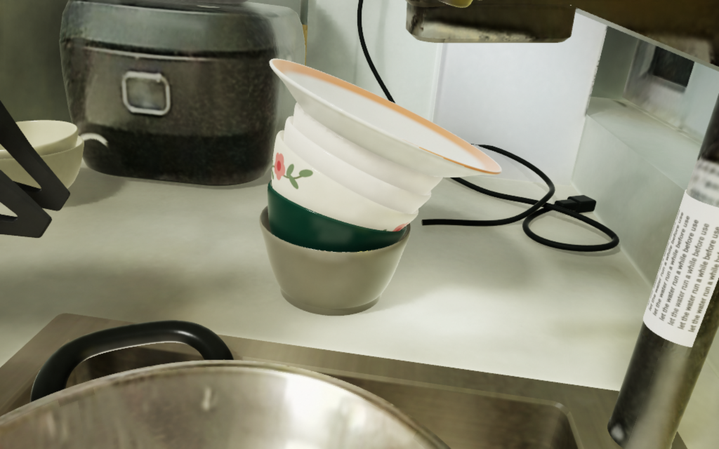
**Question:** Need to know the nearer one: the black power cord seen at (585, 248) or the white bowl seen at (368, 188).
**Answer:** the white bowl

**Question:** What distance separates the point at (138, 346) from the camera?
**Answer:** about 39.8 cm

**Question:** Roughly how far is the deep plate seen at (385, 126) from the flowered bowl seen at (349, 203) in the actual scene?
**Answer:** about 13.8 cm

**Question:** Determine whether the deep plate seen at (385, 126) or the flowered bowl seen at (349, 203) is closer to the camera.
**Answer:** the flowered bowl

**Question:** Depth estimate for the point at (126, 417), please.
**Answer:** about 33.6 cm

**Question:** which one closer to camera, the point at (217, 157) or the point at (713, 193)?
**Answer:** the point at (713, 193)

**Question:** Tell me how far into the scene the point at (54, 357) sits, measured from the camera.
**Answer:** about 34.0 cm

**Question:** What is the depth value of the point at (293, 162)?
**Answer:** about 40.2 cm

